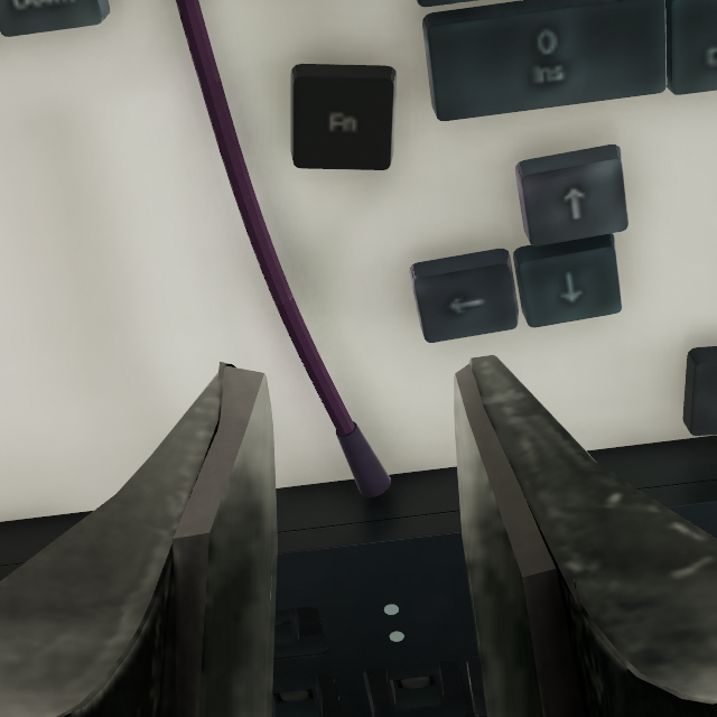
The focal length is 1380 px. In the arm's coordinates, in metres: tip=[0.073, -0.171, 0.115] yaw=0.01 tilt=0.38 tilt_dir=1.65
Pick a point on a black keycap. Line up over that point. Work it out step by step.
Black keycap: pixel (359, 96)
Going straight down, the gripper lands at: (352, 90)
Offset right in the picture ~ 0.000 m
Offset up in the picture ~ -0.001 m
Picture right, in the arm's axes = (cos(yaw), sin(yaw)) = (cos(0.01), sin(0.01)) = (1.000, 0.010)
Picture up, in the arm's axes = (-sin(yaw), cos(yaw)) = (-0.010, 1.000)
Move = offset right * picture right + offset up * picture up = 0.000 * (1.000, 0.010) + (-0.001) * (-0.010, 1.000) = (0.000, -0.001) m
Goal = tip + move = (0.073, -0.171) + (0.000, -0.001) = (0.073, -0.172) m
Length of the move = sqrt(0.000**2 + (-0.001)**2) = 0.001 m
Lined up before moving (within 0.02 m)? 0.001 < 0.02, so yes
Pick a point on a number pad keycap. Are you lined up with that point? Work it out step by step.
Number pad keycap: pixel (515, 38)
Going straight down, the gripper lands at: (352, 90)
Offset right in the picture ~ 0.023 m
Offset up in the picture ~ 0.007 m
Picture right, in the arm's axes = (cos(yaw), sin(yaw)) = (cos(0.01), sin(0.01)) = (1.000, 0.010)
Picture up, in the arm's axes = (-sin(yaw), cos(yaw)) = (-0.010, 1.000)
Move = offset right * picture right + offset up * picture up = 0.023 * (1.000, 0.010) + 0.007 * (-0.010, 1.000) = (0.023, 0.007) m
Goal = tip + move = (0.073, -0.171) + (0.023, 0.007) = (0.096, -0.164) m
Length of the move = sqrt(0.023**2 + 0.007**2) = 0.024 m
Lined up (within 0.02 m)? 0.024 >= 0.02, so no
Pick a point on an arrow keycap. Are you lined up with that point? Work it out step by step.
Arrow keycap: pixel (486, 305)
Going straight down, the gripper lands at: (352, 90)
Offset right in the picture ~ 0.020 m
Offset up in the picture ~ -0.038 m
Picture right, in the arm's axes = (cos(yaw), sin(yaw)) = (cos(0.01), sin(0.01)) = (1.000, 0.010)
Picture up, in the arm's axes = (-sin(yaw), cos(yaw)) = (-0.010, 1.000)
Move = offset right * picture right + offset up * picture up = 0.020 * (1.000, 0.010) + (-0.038) * (-0.010, 1.000) = (0.020, -0.038) m
Goal = tip + move = (0.073, -0.171) + (0.020, -0.038) = (0.093, -0.209) m
Length of the move = sqrt(0.020**2 + (-0.038)**2) = 0.043 m
Lined up (within 0.02 m)? 0.043 >= 0.02, so no
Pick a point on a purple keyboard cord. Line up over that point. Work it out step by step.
Purple keyboard cord: pixel (247, 202)
Going straight down, the gripper lands at: (352, 90)
Offset right in the picture ~ -0.017 m
Offset up in the picture ~ -0.019 m
Picture right, in the arm's axes = (cos(yaw), sin(yaw)) = (cos(0.01), sin(0.01)) = (1.000, 0.010)
Picture up, in the arm's axes = (-sin(yaw), cos(yaw)) = (-0.010, 1.000)
Move = offset right * picture right + offset up * picture up = -0.017 * (1.000, 0.010) + (-0.019) * (-0.010, 1.000) = (-0.017, -0.019) m
Goal = tip + move = (0.073, -0.171) + (-0.017, -0.019) = (0.056, -0.190) m
Length of the move = sqrt((-0.017)**2 + (-0.019)**2) = 0.025 m
Lined up before moving (within 0.02 m)? 0.025 >= 0.02, so no
